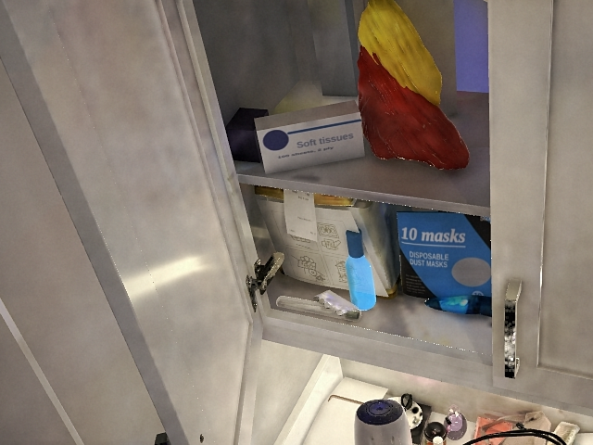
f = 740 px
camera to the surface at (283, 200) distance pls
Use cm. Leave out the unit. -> 108
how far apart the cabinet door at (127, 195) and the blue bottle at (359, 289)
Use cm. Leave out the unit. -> 52
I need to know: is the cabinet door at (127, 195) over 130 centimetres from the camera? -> no
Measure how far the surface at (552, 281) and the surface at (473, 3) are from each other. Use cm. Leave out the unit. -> 41
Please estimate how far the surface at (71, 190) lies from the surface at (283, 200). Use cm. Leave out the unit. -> 55
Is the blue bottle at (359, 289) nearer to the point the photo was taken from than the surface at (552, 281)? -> no
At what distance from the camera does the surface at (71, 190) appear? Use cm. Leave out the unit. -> 55
